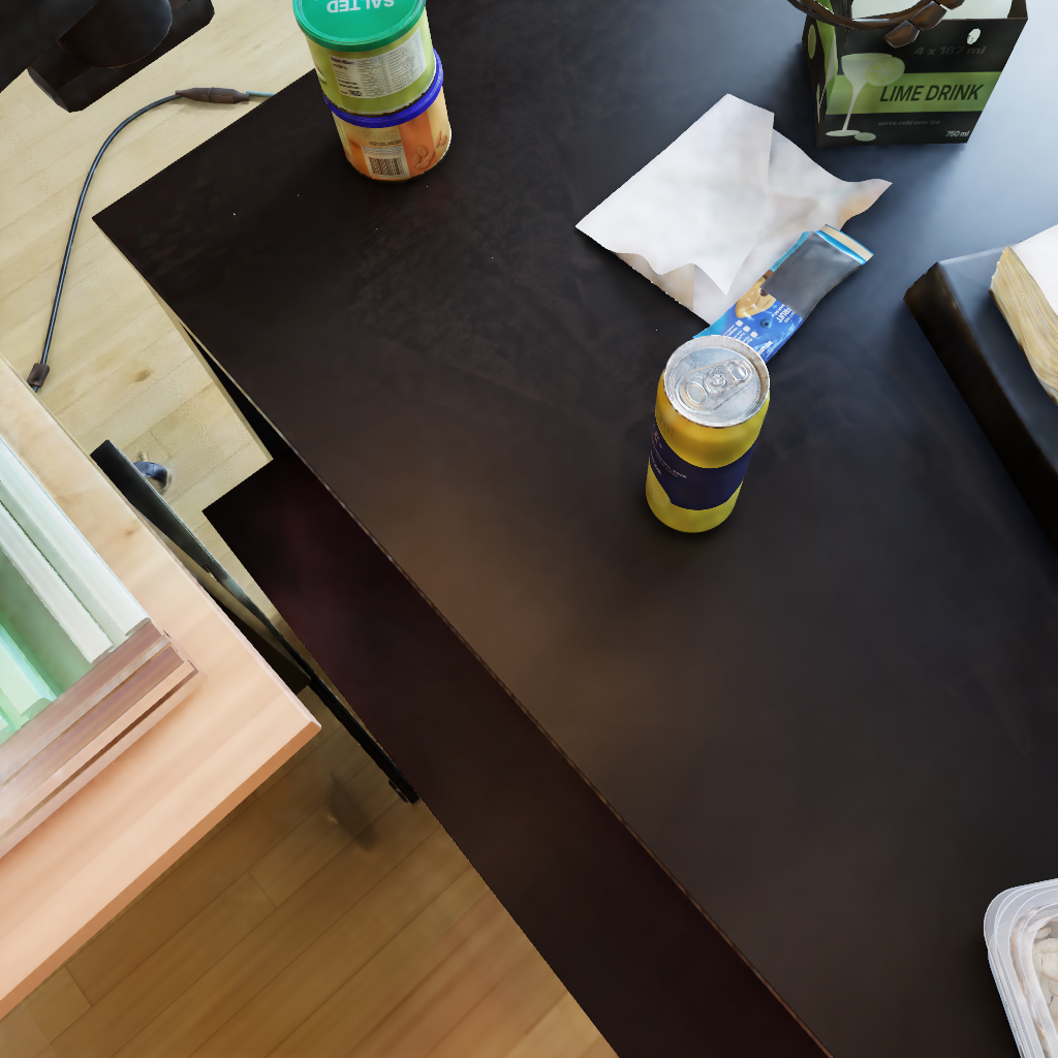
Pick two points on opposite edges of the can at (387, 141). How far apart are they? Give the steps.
Real size: about 8.2 cm
Opposite edges: (344, 152), (450, 127)
Size in the image = sqrt((450 - 344)^2 + (152 - 127)^2) = 109 px
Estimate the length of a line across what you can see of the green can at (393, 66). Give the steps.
Real size: about 8.2 cm
Opposite edges: (320, 85), (434, 57)
Size in the image = sqrt((434 - 320)^2 + (85 - 57)^2) = 117 px
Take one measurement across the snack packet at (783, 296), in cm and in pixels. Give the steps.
Real size: about 4.4 cm
Opposite edges: (763, 274), (804, 319)
Size in the image = sqrt((804 - 763)^2 + (319 - 274)^2) = 61 px
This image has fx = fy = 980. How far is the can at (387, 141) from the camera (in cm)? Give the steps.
Distance from the camera = focal length * real size / size in the image = 980 * 8.2 / 109 = 73.7 cm
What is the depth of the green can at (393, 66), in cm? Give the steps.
Distance from the camera = focal length * real size / size in the image = 980 * 8.2 / 117 = 68.7 cm
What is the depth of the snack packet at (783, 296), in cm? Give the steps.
Distance from the camera = focal length * real size / size in the image = 980 * 4.4 / 61 = 70.7 cm
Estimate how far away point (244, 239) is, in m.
0.733
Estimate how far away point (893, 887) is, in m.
0.541
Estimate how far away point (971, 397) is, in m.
0.637
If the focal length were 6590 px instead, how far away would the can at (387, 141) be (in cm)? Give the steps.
Distance from the camera = focal length * real size / size in the image = 6590 * 8.2 / 109 = 495.8 cm
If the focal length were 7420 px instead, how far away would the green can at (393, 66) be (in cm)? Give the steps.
Distance from the camera = focal length * real size / size in the image = 7420 * 8.2 / 117 = 520.0 cm
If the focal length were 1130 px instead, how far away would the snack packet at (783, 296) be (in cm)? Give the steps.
Distance from the camera = focal length * real size / size in the image = 1130 * 4.4 / 61 = 81.5 cm
